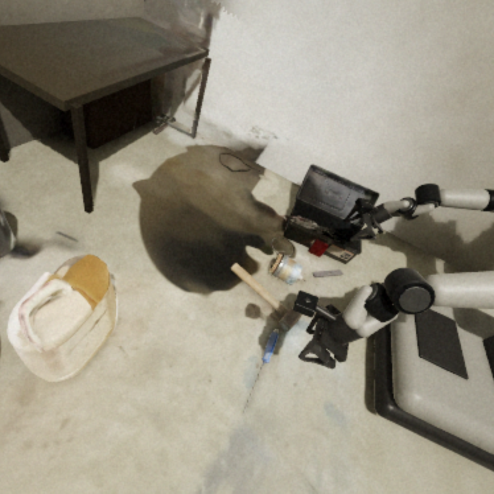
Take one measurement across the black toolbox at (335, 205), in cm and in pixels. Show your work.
Physical size ≈ 38.5 cm
Edges: (314, 254), (348, 179)
Size in the image = √((348 − 314)² + (254 − 179)²) = 82 px
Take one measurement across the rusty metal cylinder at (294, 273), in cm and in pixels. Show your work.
Physical size ≈ 15.0 cm
Edges: (273, 261), (306, 281)
Size in the image = √((306 − 273)² + (281 − 261)²) = 39 px
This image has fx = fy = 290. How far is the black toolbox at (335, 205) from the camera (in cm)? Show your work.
Depth = focal length × physical size / size in the image = 290 × 38.5 / 82 = 136.2 cm
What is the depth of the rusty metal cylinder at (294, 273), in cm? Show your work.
Depth = focal length × physical size / size in the image = 290 × 15.0 / 39 = 111.5 cm
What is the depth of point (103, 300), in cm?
64.6
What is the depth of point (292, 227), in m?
1.200
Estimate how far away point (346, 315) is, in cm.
53.3
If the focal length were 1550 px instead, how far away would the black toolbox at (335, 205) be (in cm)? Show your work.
Depth = focal length × physical size / size in the image = 1550 × 38.5 / 82 = 727.7 cm
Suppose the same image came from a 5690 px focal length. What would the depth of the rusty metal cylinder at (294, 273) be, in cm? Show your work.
Depth = focal length × physical size / size in the image = 5690 × 15.0 / 39 = 2188.5 cm
